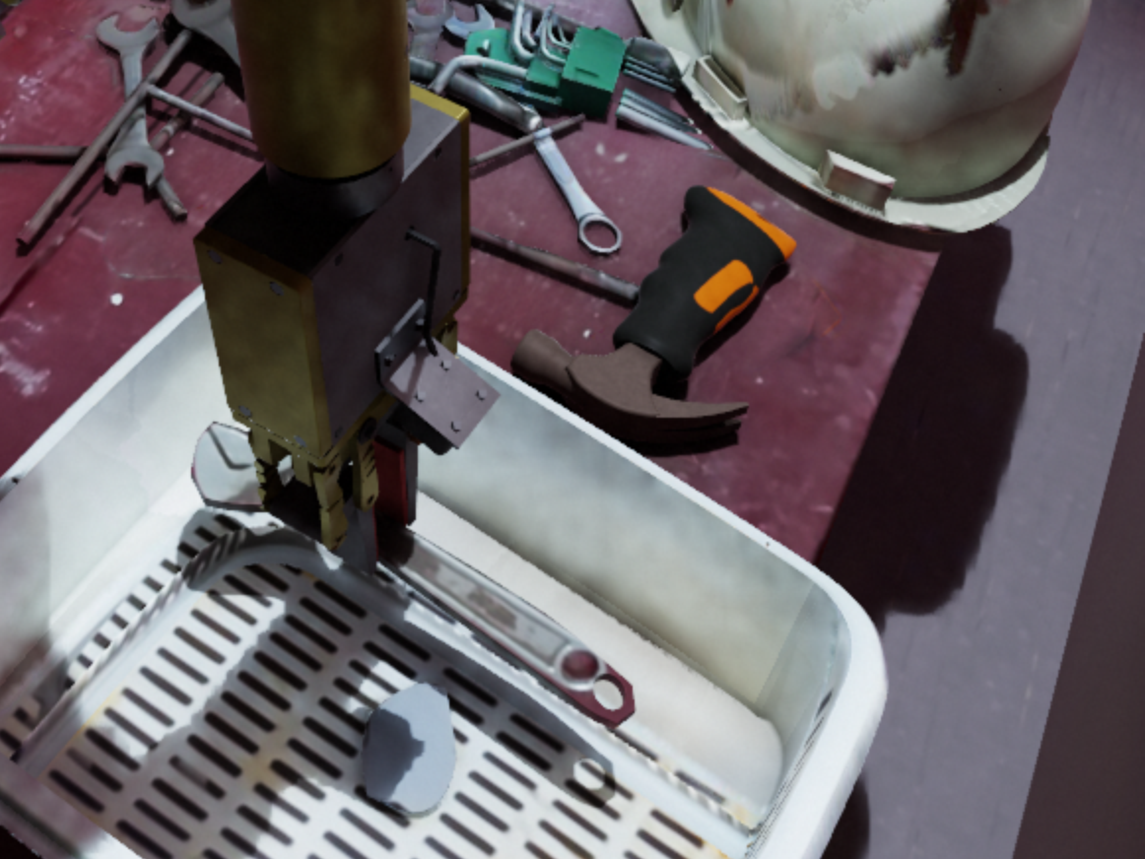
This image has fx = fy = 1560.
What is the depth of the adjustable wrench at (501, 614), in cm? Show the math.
Real size ≈ 2.3 cm
Opposite edges: (483, 639), (516, 595)
Size in pixels = √((516 - 483)² + (639 - 595)²) = 55 px
Distance = focal length × real size / size in pixels = 1560 × 2.3 / 55 = 65.2 cm
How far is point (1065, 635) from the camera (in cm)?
185.5
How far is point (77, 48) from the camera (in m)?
0.854
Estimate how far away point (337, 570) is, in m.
0.688
